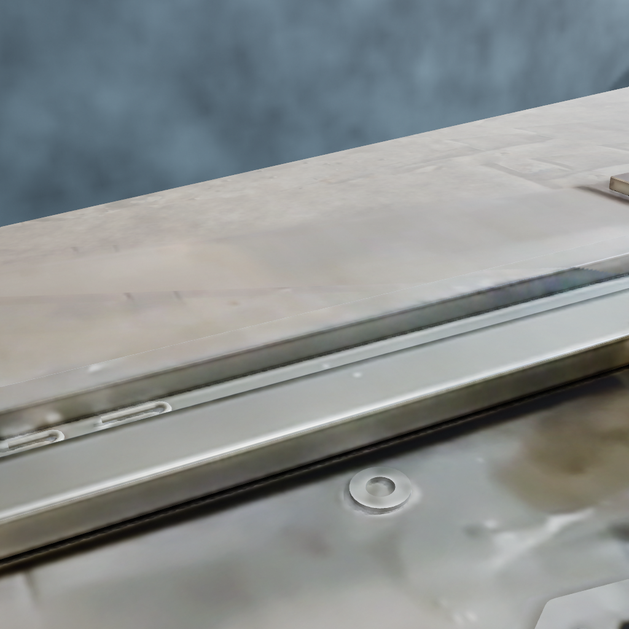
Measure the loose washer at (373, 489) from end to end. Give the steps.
Actual size ≈ 2.7 cm
Endpoints: (349, 489), (411, 489)
Size in the image = 411 - 349 = 62 px
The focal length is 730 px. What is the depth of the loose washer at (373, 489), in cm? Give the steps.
Distance from the camera = focal length · actual size / size in the image = 730 · 2.7 / 62 = 31.8 cm
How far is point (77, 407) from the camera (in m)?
0.376
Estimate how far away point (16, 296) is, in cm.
52.4
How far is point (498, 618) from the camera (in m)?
0.254
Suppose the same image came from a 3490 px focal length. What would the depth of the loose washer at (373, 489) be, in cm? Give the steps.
Distance from the camera = focal length · actual size / size in the image = 3490 · 2.7 / 62 = 152.0 cm
